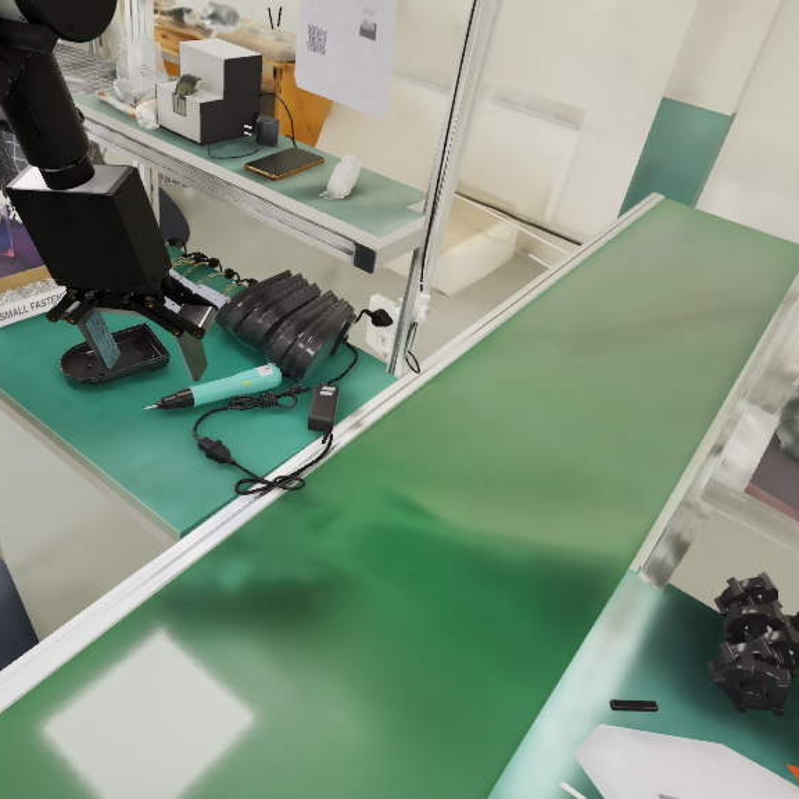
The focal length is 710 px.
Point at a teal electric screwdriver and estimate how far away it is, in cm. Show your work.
Location: (181, 397)
Endpoints: (157, 409), (281, 372)
Span in pixels = √((281 − 157)² + (409 − 372)²) = 129 px
Real span ≈ 23.0 cm
Distance = focal length × real span ÷ span in pixels = 710 × 23.0 ÷ 129 = 126.6 cm
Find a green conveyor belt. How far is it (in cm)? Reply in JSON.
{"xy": [617, 365], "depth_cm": 156.5}
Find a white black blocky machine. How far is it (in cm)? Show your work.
Location: (210, 97)
Endpoints: (155, 92), (260, 92)
Span in pixels = 260 − 155 = 105 px
Real span ≈ 19.3 cm
Distance = focal length × real span ÷ span in pixels = 710 × 19.3 ÷ 105 = 130.5 cm
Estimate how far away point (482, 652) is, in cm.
94.9
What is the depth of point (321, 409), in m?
1.244
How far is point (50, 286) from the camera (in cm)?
147.8
